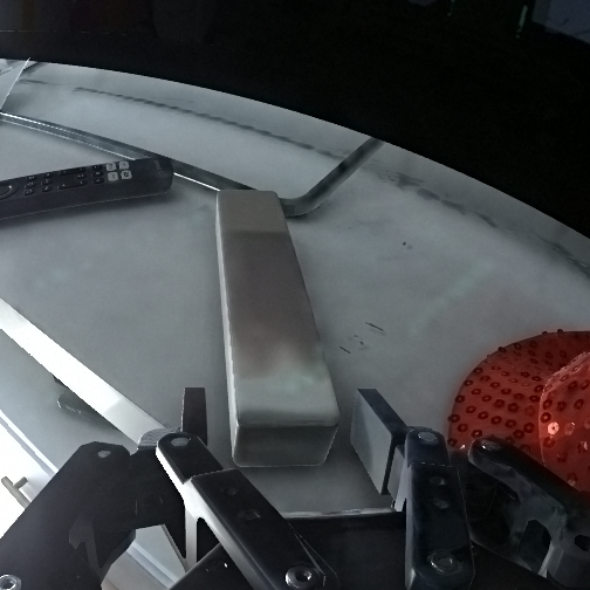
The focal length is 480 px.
Q1. The black remote control at (153, 182) or the long grey box at (285, 391): which one is nearer the camera?
A1. the long grey box

Q2. What's the camera's distance to the surface at (135, 314)?
A2. 21.3 centimeters

Q3. Which one is closer to the lens, the surface at (272, 390) or the surface at (122, 215), in this image?
A3. the surface at (272, 390)

Q4. How far is the black remote control at (153, 182) away from the long grey box at (285, 391)?
A4. 18.8 centimeters

